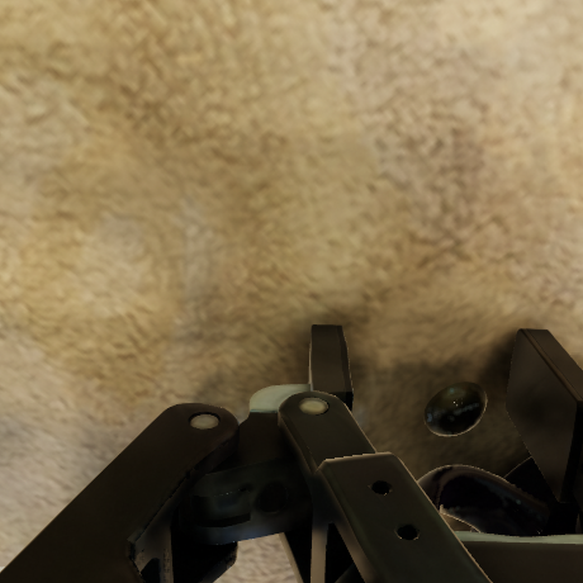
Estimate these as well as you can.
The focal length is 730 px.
Q: Compute the lateral displacement of point (x=13, y=434) from the center of the fingertips.
A: Left by 0.102 m.
Q: how far till the fingertips are even with point (x=13, y=434)
A: About 0.005 m.
Q: In the end effector frame, what up/down move lines me up with point (x=13, y=434)?
A: Down by 0.024 m.
